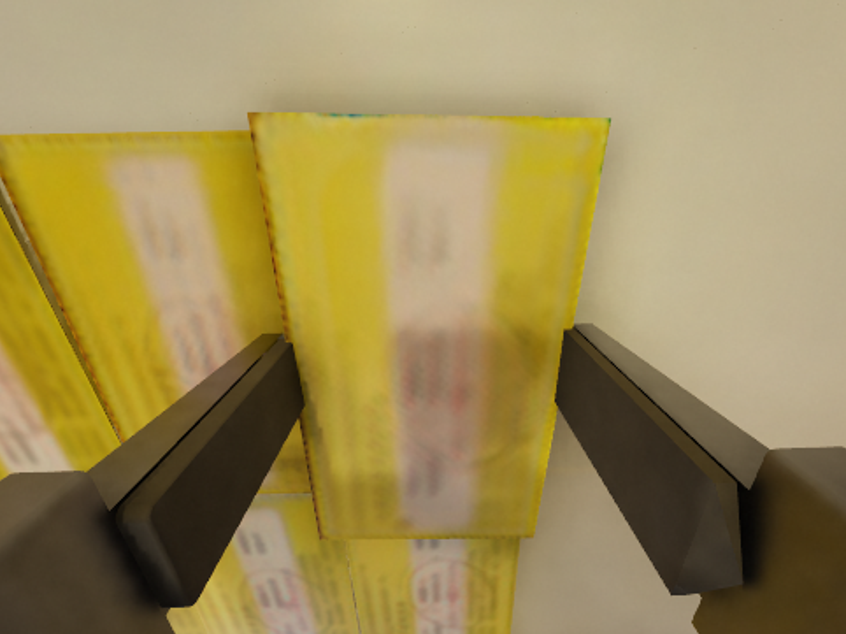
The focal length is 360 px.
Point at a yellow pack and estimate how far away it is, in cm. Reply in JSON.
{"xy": [376, 262], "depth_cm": 6.2}
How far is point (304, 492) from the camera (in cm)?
10.4
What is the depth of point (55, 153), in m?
0.069
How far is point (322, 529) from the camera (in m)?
0.089
